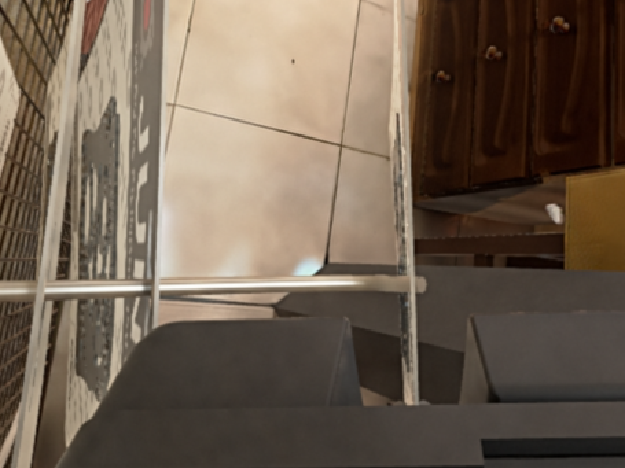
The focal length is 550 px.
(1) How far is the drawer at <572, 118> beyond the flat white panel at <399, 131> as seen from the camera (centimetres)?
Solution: 52.1 centimetres
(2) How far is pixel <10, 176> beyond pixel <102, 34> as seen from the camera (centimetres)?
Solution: 16.3 centimetres
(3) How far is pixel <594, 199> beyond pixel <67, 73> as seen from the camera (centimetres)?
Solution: 57.8 centimetres
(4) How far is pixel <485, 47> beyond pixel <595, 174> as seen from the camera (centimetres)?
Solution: 27.1 centimetres
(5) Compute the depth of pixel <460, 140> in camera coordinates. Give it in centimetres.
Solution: 100.3 centimetres
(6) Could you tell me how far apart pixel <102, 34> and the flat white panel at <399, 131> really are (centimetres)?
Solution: 15.8 centimetres
